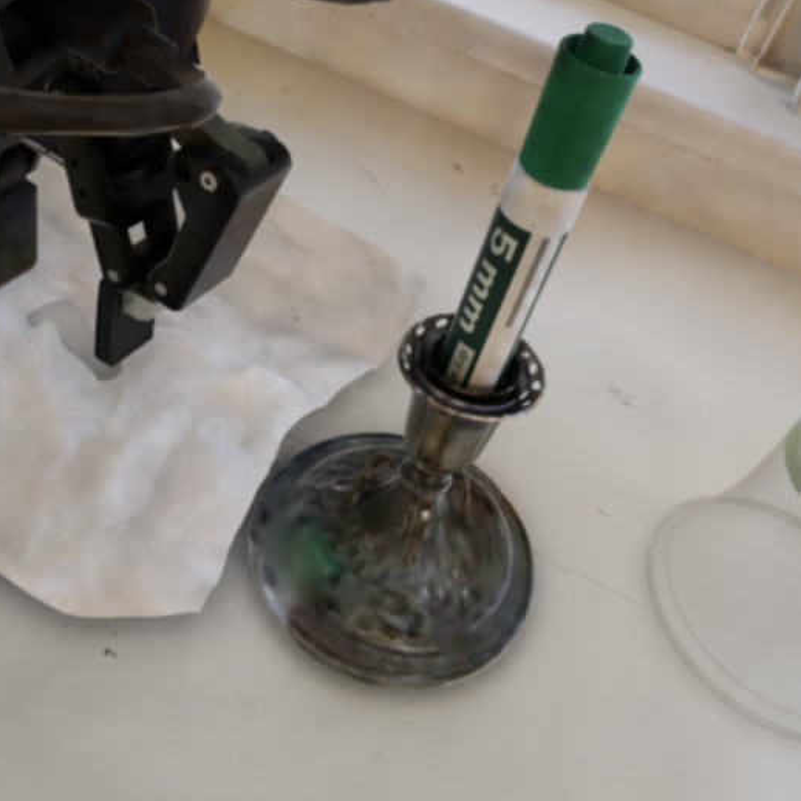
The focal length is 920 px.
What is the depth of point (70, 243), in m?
0.366
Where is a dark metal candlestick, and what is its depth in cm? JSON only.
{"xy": [430, 571], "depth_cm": 27.7}
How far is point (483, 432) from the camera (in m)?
0.243
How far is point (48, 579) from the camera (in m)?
0.247
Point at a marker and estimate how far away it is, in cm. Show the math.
Position in the image: (498, 266)
Edge pixels: (474, 264), (541, 292)
Size in pixels = √((541 − 474)² + (292 − 264)²) = 73 px
Actual size ≈ 1.7 cm
Distance from the camera = focal length × actual size / size in pixels = 920 × 1.7 / 73 = 21.4 cm
